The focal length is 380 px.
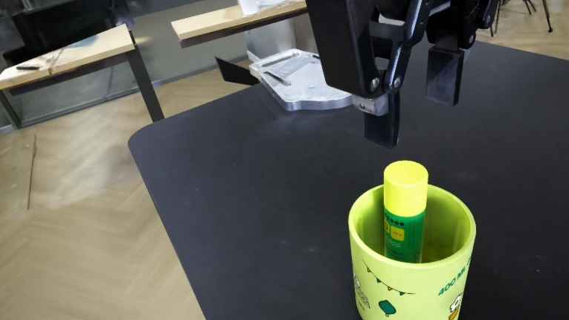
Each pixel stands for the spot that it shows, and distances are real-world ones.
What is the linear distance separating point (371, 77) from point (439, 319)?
191mm

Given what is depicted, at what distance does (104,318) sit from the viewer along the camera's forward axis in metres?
1.241

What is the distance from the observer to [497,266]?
1.098ft

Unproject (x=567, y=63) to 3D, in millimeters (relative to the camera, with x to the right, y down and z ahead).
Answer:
(469, -159, 623)

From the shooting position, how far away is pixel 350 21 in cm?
15.7

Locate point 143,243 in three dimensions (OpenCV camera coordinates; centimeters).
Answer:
(-56.3, 33.4, 150.3)

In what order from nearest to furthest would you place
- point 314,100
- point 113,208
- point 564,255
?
point 564,255 < point 314,100 < point 113,208

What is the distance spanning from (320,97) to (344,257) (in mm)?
325

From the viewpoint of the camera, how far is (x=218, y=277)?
14.70 inches

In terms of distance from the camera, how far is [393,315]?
0.271 m

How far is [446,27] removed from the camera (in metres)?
0.225

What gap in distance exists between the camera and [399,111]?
0.211 metres

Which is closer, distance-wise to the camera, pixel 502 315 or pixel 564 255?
pixel 502 315

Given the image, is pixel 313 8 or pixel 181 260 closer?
pixel 313 8

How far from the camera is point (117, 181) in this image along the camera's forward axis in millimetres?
1907

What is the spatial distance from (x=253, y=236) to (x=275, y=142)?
18.9cm

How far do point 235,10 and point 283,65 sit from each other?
0.886m

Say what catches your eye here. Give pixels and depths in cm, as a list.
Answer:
- glue stick (410, 242): 28.9 cm
